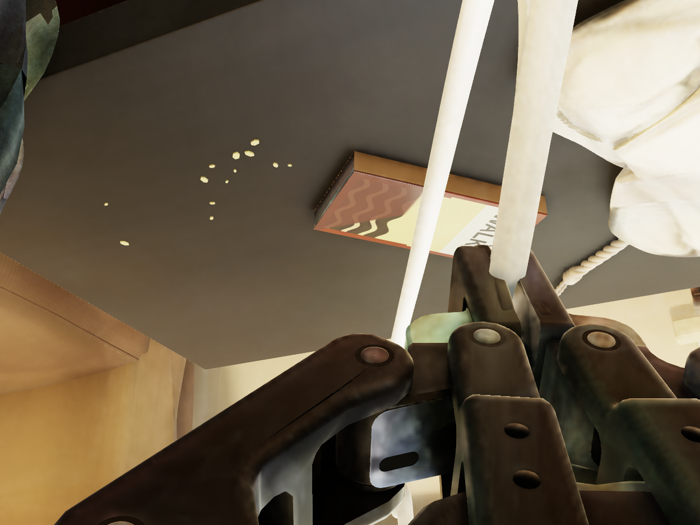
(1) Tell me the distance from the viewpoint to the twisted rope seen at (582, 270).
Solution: About 80.5 cm
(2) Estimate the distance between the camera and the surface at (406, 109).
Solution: About 59.6 cm
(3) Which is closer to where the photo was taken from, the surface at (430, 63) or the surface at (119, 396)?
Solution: The surface at (430, 63)
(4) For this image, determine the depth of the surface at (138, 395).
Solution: About 112.7 cm
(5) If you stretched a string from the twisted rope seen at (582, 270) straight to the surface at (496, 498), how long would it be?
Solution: About 75.5 cm
